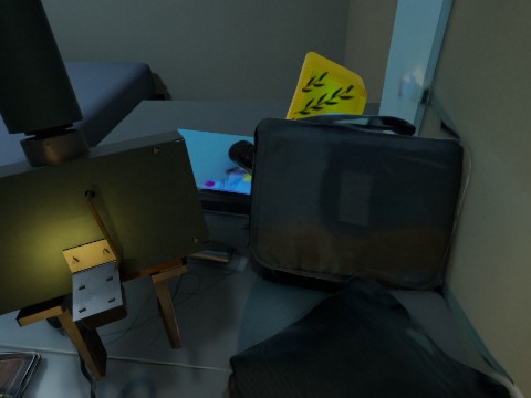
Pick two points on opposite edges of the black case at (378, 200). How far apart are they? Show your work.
Actual span: about 25.6 cm
Endpoints: (251, 186), (457, 210)
Span in pixels = sqrt((457 - 251)^2 + (210 - 186)^2) = 207 px
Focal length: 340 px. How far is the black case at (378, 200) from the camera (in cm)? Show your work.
Distance from the camera = focal length * actual span / span in pixels = 340 * 25.6 / 207 = 42.0 cm
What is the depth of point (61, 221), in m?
0.208
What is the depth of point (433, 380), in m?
0.308
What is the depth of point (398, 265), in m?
0.436
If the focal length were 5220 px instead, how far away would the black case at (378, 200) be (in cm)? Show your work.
Distance from the camera = focal length * actual span / span in pixels = 5220 * 25.6 / 207 = 645.6 cm
